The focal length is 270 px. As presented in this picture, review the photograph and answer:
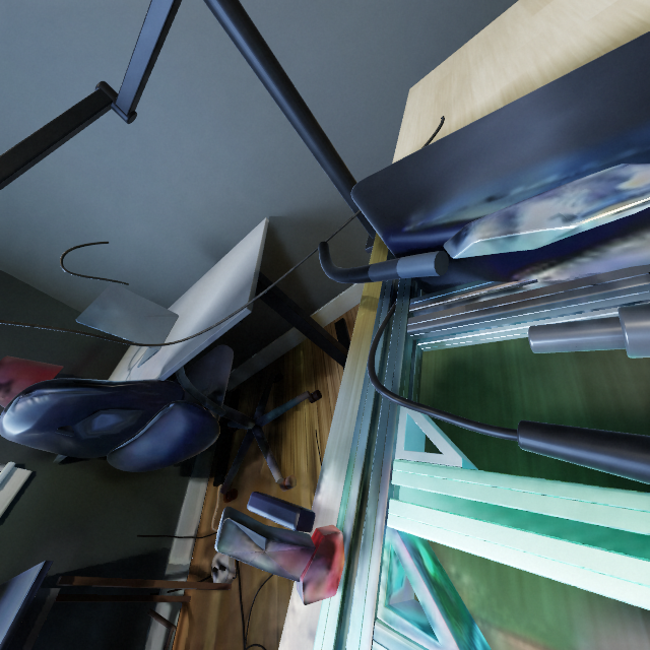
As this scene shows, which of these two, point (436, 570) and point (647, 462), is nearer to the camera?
point (647, 462)

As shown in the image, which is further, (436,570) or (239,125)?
(239,125)

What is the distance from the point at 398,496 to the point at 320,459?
1.106 meters

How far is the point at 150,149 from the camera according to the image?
1.092 meters

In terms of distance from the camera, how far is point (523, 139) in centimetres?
19.2

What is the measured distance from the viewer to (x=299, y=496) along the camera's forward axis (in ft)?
3.746

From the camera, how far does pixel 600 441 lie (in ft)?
0.281

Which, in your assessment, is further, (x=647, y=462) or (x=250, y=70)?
(x=250, y=70)

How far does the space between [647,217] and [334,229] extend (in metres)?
1.323

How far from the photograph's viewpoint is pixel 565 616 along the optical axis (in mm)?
124

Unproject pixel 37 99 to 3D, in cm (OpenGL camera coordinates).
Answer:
(-103.9, 81.5, -96.6)

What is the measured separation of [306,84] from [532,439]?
4.355ft

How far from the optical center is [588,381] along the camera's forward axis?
166 mm

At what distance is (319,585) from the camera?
0.480 ft

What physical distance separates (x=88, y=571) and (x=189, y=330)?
1.032 metres

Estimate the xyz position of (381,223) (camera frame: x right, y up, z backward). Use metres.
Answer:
(0.054, 0.097, -0.258)

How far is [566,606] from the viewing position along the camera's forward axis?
126mm
